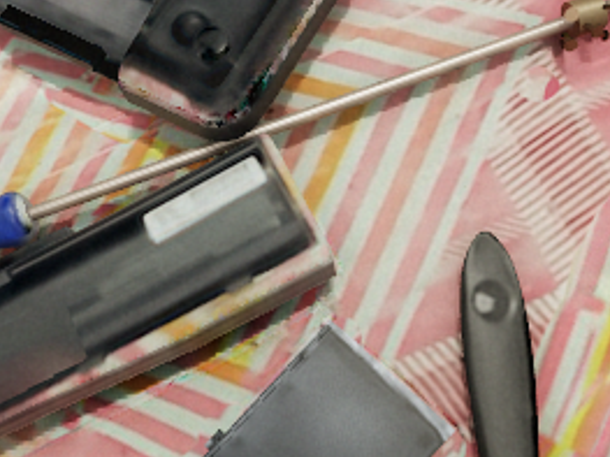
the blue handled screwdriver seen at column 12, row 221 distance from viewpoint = 10.0 inches
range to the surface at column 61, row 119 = 11.3 inches
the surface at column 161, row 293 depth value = 9.5 inches
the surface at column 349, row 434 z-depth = 9.6 inches
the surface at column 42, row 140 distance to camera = 11.3 inches
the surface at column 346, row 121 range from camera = 11.0 inches
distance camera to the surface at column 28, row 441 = 10.0 inches
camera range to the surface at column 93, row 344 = 9.4 inches
